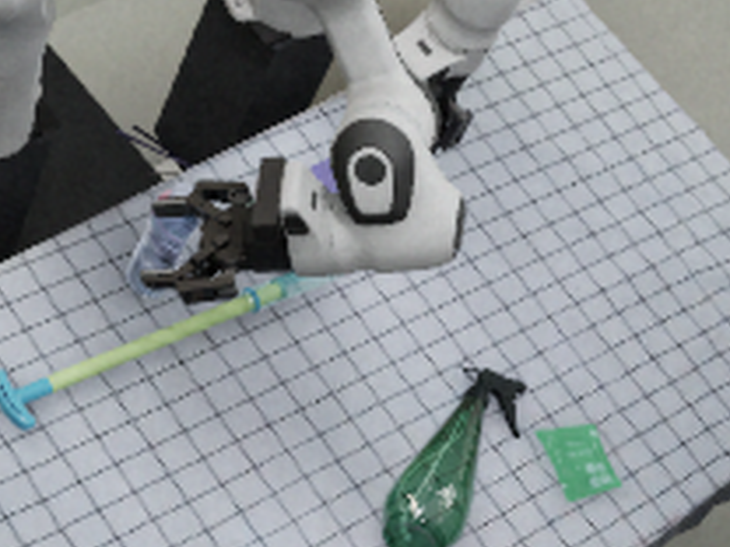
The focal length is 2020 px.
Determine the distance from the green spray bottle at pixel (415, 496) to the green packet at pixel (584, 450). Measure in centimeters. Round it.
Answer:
31
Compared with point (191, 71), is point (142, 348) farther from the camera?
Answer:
no
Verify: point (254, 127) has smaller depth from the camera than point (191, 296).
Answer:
no
